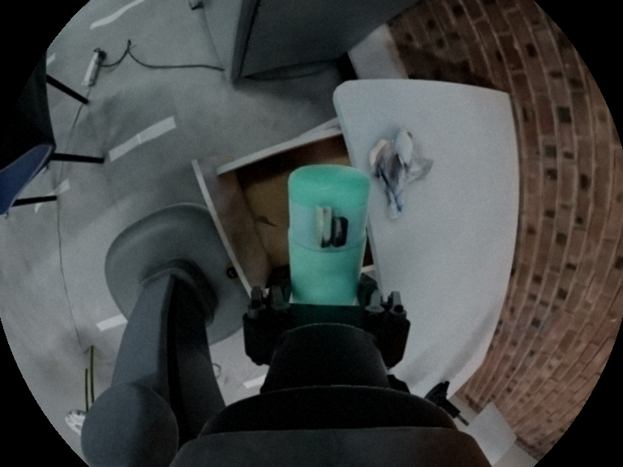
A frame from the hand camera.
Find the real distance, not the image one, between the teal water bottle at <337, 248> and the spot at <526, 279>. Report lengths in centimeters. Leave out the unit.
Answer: 87.7
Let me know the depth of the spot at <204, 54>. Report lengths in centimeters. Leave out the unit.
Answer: 67.1
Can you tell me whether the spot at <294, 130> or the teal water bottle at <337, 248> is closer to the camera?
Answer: teal water bottle at <337, 248>
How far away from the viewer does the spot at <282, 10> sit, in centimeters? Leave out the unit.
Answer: 36.8
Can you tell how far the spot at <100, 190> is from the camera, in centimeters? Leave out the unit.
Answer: 64.6
